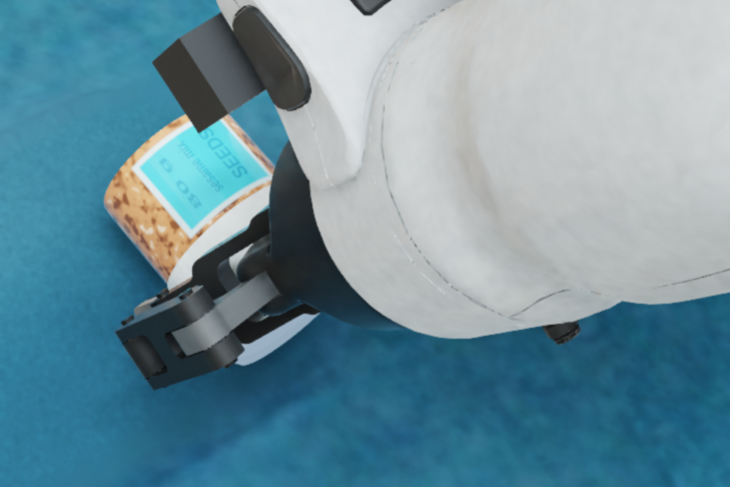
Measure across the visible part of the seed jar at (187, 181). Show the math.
True size ≈ 6.2 cm
Edges: (129, 238), (243, 129)
Size in pixels = √((243 - 129)² + (238 - 129)²) = 158 px
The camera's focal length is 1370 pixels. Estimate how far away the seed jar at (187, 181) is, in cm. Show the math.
Depth = focal length · true size / size in pixels = 1370 · 6.2 / 158 = 53.8 cm
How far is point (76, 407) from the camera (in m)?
0.53
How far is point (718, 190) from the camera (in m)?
0.25
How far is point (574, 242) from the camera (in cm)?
28.8
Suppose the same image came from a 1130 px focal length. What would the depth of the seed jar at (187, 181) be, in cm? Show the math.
Depth = focal length · true size / size in pixels = 1130 · 6.2 / 158 = 44.3 cm
